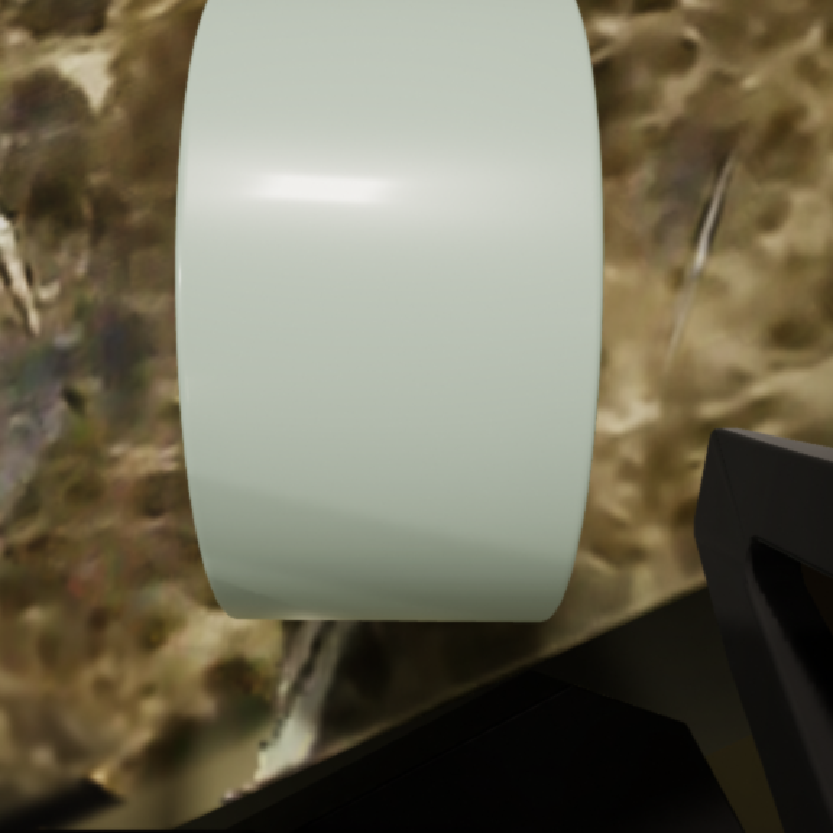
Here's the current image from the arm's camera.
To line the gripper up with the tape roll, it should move 1 cm right and 3 cm up.
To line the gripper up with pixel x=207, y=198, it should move 1 cm left and 3 cm up.
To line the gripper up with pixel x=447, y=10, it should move 1 cm right and 5 cm up.
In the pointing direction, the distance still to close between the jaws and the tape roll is 1 cm.
